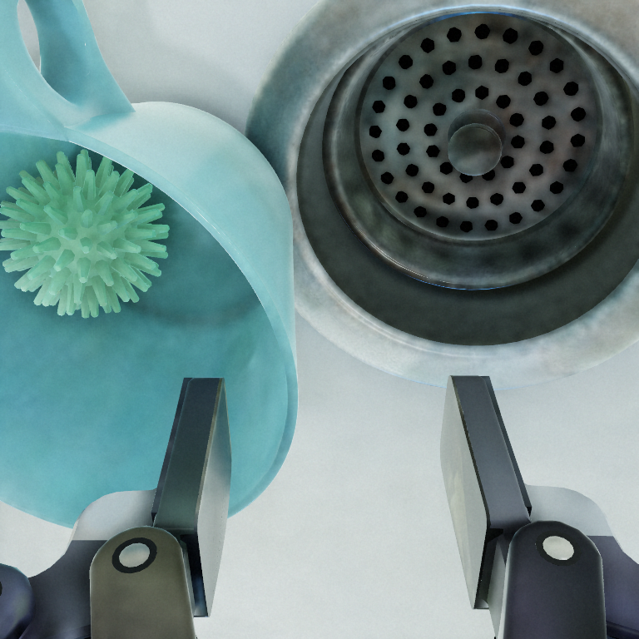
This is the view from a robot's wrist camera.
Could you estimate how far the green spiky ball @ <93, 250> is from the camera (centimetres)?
17.4 cm
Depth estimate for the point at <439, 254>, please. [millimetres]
236 mm
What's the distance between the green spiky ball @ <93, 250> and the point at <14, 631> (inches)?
3.9 in
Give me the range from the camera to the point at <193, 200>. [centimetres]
12.3 cm
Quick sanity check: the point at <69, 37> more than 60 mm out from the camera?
yes
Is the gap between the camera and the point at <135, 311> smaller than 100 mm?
no
